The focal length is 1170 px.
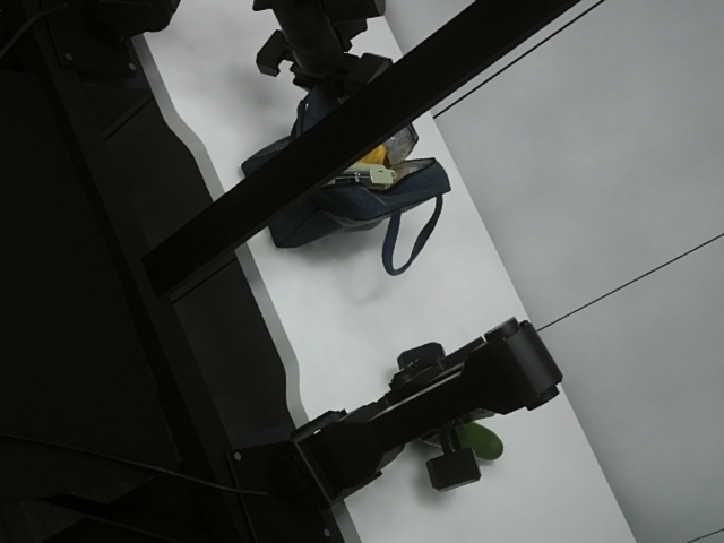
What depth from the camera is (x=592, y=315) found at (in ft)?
6.091

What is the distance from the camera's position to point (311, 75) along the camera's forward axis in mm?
1453

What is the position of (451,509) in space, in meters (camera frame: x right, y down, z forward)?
(0.119, 0.314, 1.550)

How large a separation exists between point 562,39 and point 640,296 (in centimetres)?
42.2

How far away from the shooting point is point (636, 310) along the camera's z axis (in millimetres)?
1813

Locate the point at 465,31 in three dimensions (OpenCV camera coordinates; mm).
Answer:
(92, -214, 1044)

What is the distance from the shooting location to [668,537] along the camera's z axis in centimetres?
181.5

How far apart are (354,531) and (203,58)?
0.670 metres

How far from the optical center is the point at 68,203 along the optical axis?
4.329 ft

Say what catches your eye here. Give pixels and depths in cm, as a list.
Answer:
- black cable [213,484]: 122.1 cm
- dark blue lunch bag [348,216]: 146.1 cm

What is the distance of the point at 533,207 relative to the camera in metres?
1.900

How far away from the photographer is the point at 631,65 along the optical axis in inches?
70.17

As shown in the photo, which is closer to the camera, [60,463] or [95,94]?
[60,463]

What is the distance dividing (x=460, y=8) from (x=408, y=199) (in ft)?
1.842

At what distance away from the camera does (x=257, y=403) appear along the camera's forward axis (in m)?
2.307

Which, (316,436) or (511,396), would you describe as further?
(316,436)

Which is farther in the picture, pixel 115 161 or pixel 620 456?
pixel 115 161

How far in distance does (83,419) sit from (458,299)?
0.741 meters
